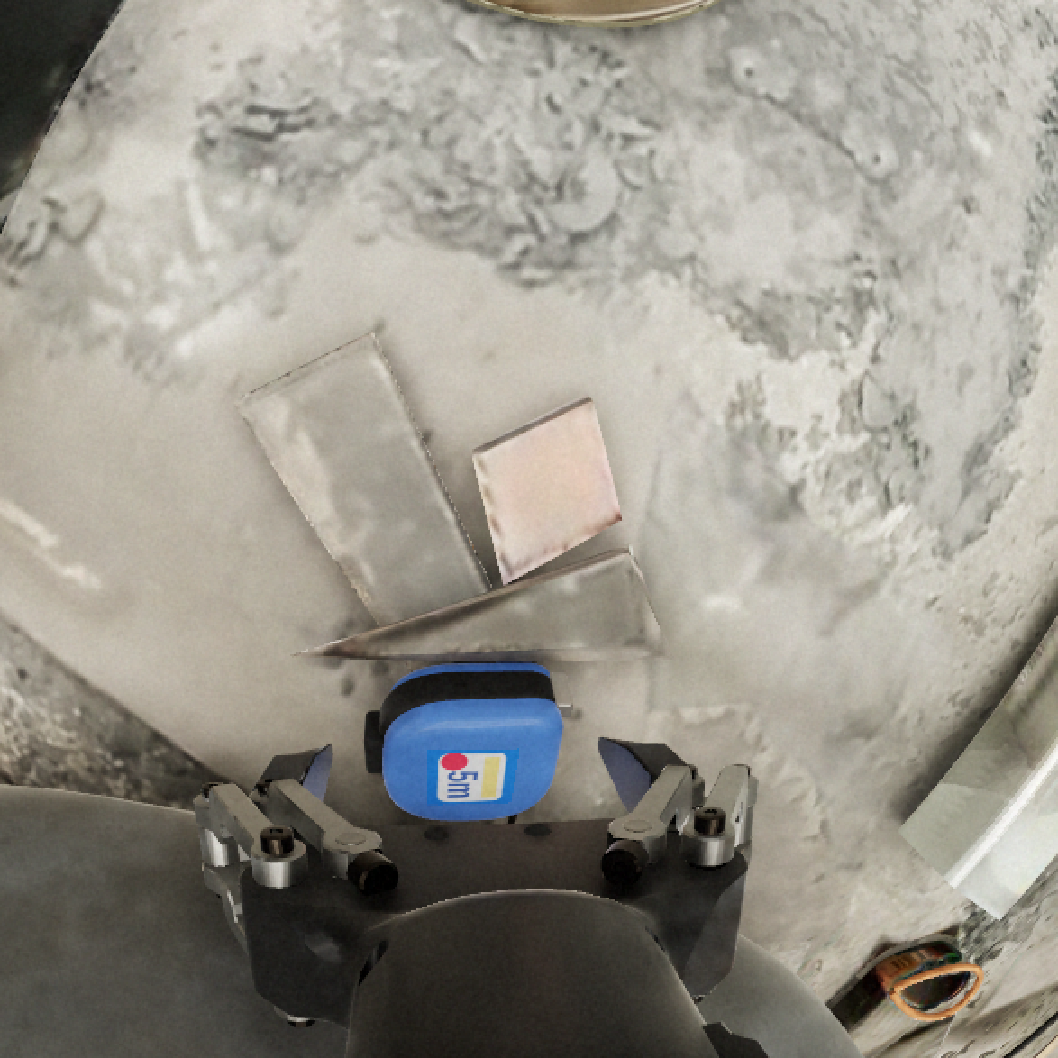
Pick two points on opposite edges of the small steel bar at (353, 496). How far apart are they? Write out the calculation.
Actual size ≈ 4.6 cm
Endpoints: (306, 519), (432, 460)
Apparent size = √((432 - 306)² + (519 - 460)²) = 139 px
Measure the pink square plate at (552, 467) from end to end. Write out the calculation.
Actual size ≈ 4.6 cm
Endpoints: (530, 420), (563, 552)
Apparent size = √((563 - 530)² + (552 - 420)²) = 136 px
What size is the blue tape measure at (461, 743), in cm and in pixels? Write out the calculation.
Actual size ≈ 6.5 cm
Endpoints: (364, 743), (560, 743)
Apparent size = 560 - 364 = 196 px
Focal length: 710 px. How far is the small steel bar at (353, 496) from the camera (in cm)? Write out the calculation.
Depth = focal length · actual size / apparent size = 710 · 4.6 / 139 = 23.5 cm
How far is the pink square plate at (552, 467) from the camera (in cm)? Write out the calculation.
Depth = focal length · actual size / apparent size = 710 · 4.6 / 136 = 24.0 cm
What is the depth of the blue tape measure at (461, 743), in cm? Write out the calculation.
Depth = focal length · actual size / apparent size = 710 · 6.5 / 196 = 23.5 cm
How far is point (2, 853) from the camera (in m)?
0.155
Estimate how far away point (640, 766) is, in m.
0.178
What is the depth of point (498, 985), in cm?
6.6
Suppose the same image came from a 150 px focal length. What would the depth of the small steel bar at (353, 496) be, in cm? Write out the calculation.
Depth = focal length · actual size / apparent size = 150 · 4.6 / 139 = 5.0 cm
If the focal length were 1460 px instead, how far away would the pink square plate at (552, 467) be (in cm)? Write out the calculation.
Depth = focal length · actual size / apparent size = 1460 · 4.6 / 136 = 49.4 cm
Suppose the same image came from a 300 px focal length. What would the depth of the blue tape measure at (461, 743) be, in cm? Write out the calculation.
Depth = focal length · actual size / apparent size = 300 · 6.5 / 196 = 9.9 cm
